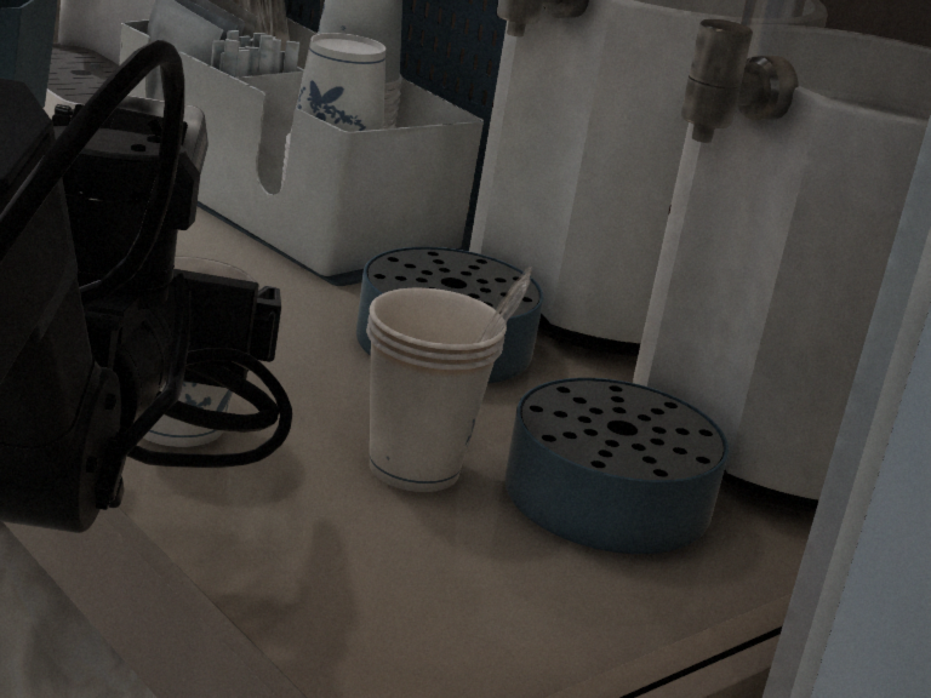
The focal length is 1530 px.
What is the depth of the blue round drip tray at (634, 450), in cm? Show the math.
Real size: about 11.3 cm
Edges: (510, 442), (718, 489)
Size in pixels = sqrt((718 - 510)^2 + (489 - 442)^2) = 213 px
Distance = focal length * real size / size in pixels = 1530 * 11.3 / 213 = 81.2 cm
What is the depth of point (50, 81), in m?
1.284
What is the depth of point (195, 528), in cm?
76.3
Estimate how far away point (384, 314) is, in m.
0.828
